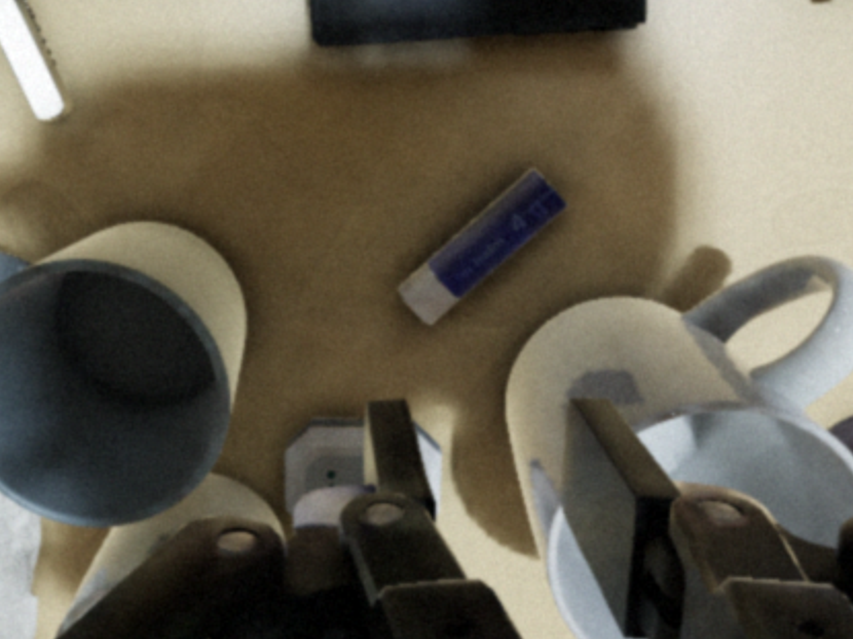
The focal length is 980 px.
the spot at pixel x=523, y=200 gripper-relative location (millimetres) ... right 50, up 6, forward 190
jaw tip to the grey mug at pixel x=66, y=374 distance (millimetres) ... 244
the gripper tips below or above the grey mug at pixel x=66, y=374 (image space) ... below
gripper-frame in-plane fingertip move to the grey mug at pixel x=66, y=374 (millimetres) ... left 120, down 65
